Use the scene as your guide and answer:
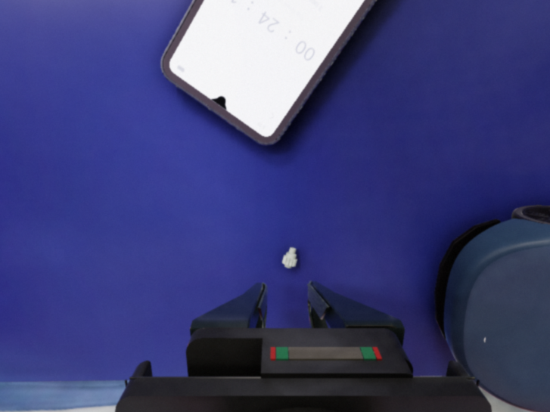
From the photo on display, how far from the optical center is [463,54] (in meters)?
0.188

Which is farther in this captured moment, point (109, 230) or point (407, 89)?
point (109, 230)

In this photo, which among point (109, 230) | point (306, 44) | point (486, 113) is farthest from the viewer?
point (109, 230)

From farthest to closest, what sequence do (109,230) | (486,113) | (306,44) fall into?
(109,230) → (486,113) → (306,44)

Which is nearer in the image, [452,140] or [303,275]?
[452,140]

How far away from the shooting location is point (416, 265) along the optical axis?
0.228 meters

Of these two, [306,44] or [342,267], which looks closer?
[306,44]

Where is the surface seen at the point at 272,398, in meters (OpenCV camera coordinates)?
(-0.001, 0.051, 0.088)

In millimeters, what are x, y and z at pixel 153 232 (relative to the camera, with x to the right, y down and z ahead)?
(-81, 18, 220)

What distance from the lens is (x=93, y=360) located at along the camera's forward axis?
250mm

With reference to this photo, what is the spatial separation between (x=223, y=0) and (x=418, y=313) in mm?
237

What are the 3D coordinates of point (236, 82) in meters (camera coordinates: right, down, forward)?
(-0.021, -0.068, 0.180)

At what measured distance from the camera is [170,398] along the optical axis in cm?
8.8

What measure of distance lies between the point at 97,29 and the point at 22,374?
10.19 inches

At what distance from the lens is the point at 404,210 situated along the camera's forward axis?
216 mm

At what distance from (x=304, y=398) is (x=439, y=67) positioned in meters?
0.189

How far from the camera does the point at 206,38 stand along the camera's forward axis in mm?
173

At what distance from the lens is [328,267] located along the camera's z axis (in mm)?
228

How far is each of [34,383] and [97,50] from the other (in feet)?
0.909

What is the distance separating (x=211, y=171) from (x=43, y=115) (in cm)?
10.6

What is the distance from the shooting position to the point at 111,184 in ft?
0.689

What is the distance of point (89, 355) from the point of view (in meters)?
0.249
